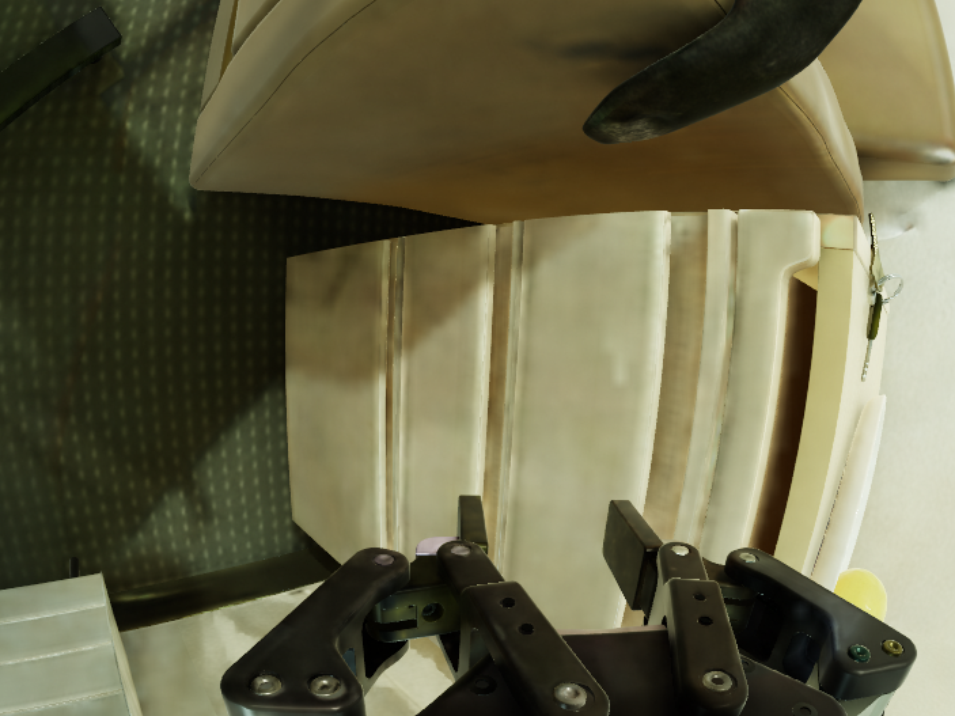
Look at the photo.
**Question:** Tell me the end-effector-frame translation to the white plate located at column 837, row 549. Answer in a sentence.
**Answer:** Reaching the white plate means the fingers travel 193 mm right, 58 mm down and 56 mm forward.

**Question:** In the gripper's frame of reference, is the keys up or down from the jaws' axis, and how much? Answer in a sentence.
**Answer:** Seen from the wrist camera, the keys sit off the gripper axis vertically, at 84 mm up.

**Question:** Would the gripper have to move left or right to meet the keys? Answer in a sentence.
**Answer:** The side of the gripper that the keys is on is the right.

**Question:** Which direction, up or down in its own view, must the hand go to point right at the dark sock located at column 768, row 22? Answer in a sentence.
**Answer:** To aim directly at the dark sock, the end effector must shift, in its own camera frame, up.

